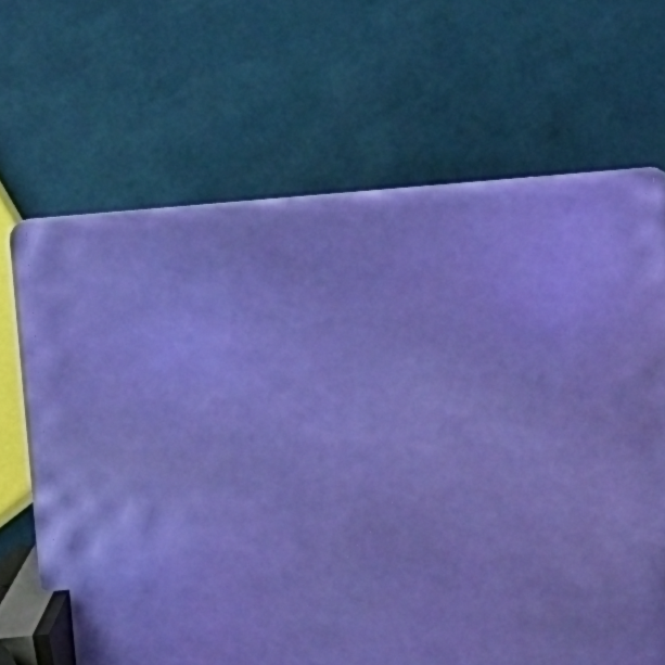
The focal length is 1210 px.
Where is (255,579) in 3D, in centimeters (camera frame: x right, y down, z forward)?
(-0.8, 2.6, 12.5)

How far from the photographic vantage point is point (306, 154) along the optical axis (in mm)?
350

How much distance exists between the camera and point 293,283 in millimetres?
125

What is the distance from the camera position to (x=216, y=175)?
0.351m

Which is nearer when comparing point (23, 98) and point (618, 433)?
point (618, 433)

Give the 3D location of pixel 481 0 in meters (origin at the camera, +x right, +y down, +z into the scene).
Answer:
(0.043, -0.097, 0.354)

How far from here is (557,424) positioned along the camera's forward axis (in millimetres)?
124

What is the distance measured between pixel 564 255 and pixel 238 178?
9.22 inches

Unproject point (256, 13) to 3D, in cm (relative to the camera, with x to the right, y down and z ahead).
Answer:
(-2.2, -9.3, 35.8)

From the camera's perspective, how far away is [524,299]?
0.125 meters

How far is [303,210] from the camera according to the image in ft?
0.412

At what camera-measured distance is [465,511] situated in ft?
0.408

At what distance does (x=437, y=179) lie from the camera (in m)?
0.346

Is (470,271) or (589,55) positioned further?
(589,55)

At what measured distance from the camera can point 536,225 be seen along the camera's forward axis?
0.125 m

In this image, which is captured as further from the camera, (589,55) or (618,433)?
(589,55)

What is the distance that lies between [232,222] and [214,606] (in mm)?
40

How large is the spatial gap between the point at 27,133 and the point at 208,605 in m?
0.258

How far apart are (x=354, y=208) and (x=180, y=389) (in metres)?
0.026

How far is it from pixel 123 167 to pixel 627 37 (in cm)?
15.1

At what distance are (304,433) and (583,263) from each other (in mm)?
34
